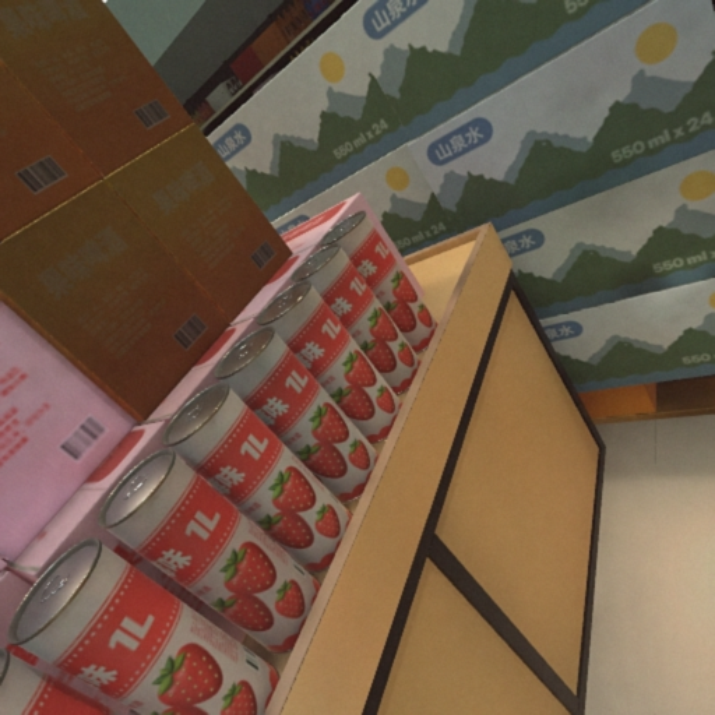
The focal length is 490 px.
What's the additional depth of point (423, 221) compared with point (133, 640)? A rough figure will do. About 71cm.
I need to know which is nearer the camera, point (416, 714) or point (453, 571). Point (416, 714).
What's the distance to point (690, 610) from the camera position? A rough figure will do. About 87cm.
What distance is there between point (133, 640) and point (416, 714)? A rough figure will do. About 36cm.
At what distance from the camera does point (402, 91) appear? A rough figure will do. About 89cm.
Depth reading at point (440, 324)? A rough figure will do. About 75cm.
